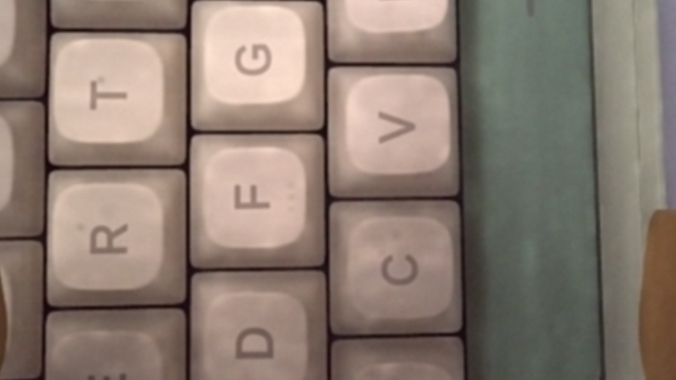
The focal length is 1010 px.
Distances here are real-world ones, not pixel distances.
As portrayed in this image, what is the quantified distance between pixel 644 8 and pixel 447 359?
0.059 m

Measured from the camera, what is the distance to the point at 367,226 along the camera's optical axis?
13.4 cm

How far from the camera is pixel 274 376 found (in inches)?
5.19

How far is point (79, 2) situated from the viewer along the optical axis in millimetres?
134

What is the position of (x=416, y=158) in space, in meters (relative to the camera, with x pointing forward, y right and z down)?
(0.134, 0.010, -0.004)

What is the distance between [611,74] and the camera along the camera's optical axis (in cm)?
14.3

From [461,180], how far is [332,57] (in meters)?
0.027

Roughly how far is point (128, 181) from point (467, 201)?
46 mm

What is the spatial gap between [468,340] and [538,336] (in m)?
0.011

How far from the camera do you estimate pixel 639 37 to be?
14.5 cm

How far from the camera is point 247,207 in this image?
13.4 cm

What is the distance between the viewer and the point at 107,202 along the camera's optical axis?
0.435ft

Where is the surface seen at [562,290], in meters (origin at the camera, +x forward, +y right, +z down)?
(0.133, 0.030, 0.013)

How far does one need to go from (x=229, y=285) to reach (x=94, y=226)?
19 mm

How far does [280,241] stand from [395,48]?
0.031m

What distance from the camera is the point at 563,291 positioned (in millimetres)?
133

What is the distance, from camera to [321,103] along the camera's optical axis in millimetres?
140

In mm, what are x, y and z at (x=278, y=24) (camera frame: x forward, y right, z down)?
(135, -8, -22)
